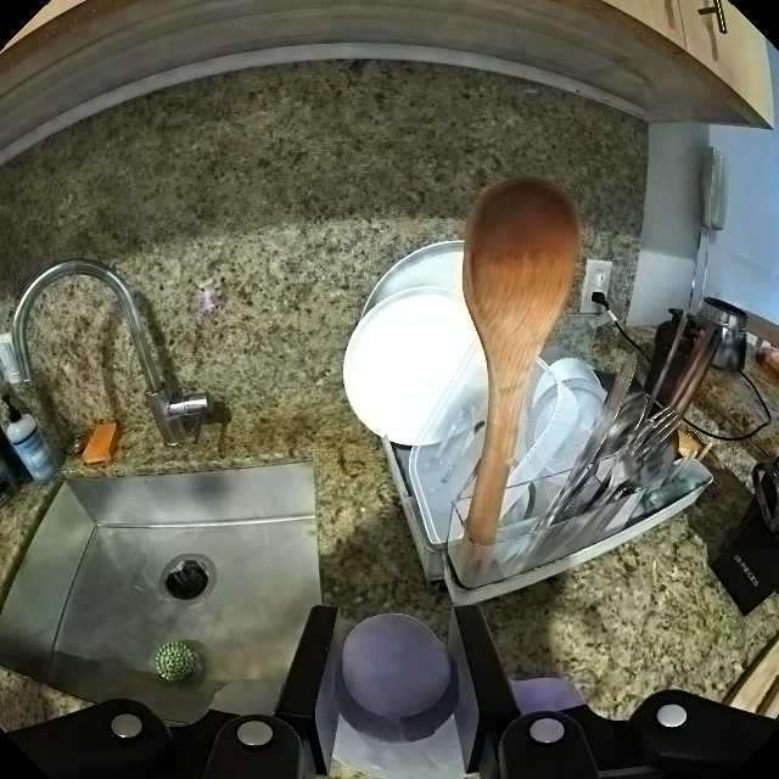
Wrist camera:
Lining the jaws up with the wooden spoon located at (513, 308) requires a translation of 6.6 centimetres right and 11.0 centimetres up.
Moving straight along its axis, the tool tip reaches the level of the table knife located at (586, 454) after 18.7 centimetres.
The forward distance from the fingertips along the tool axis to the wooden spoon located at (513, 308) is 10.6 centimetres.
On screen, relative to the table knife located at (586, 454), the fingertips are lower.
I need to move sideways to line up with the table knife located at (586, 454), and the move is 16.1 centimetres right.
